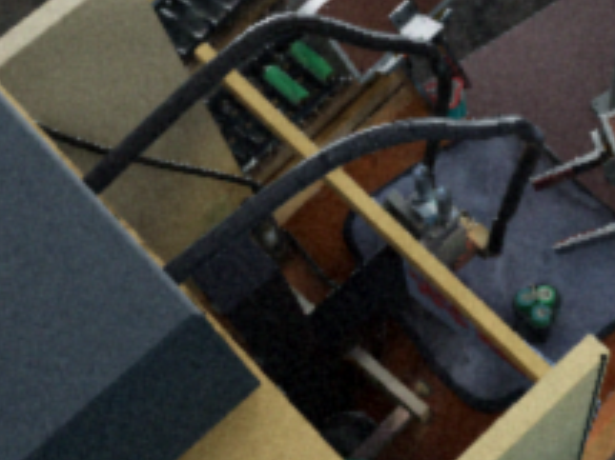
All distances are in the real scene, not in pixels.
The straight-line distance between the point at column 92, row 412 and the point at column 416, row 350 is 23.6 inches.
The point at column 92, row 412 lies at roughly 18.5 inches from the camera.
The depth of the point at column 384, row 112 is 47.2 inches.
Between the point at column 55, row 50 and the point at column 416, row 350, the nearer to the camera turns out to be the point at column 55, row 50.
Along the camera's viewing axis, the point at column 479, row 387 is 39.1 inches out.
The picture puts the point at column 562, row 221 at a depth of 41.4 inches.
